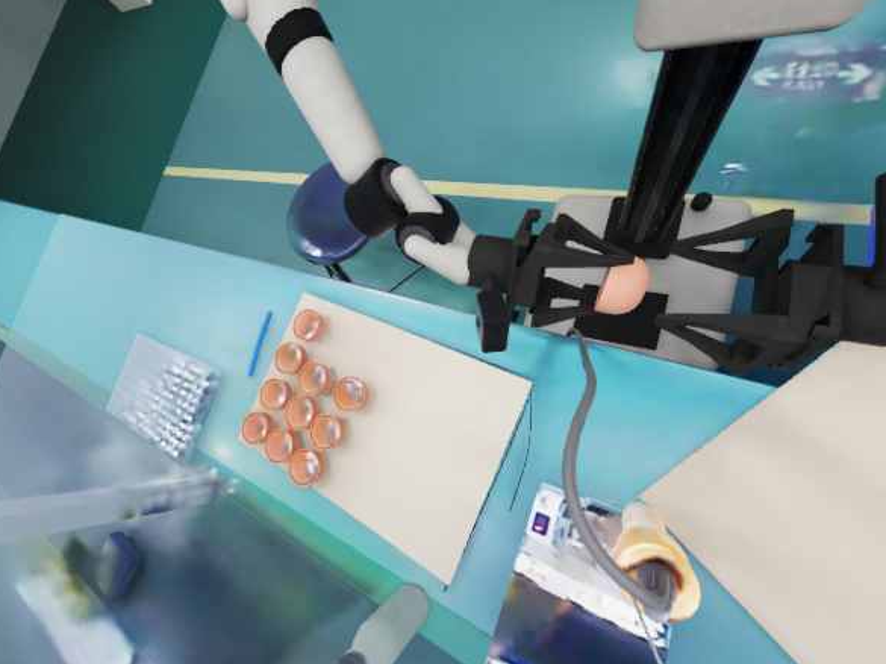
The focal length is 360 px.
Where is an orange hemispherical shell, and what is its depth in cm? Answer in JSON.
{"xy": [623, 279], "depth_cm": 31.9}
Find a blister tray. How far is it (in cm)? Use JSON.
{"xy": [155, 385], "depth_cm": 78.8}
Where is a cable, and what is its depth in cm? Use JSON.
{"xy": [579, 520], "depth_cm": 17.9}
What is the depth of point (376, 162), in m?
0.360
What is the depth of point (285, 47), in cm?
33.6
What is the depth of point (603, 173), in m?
1.252
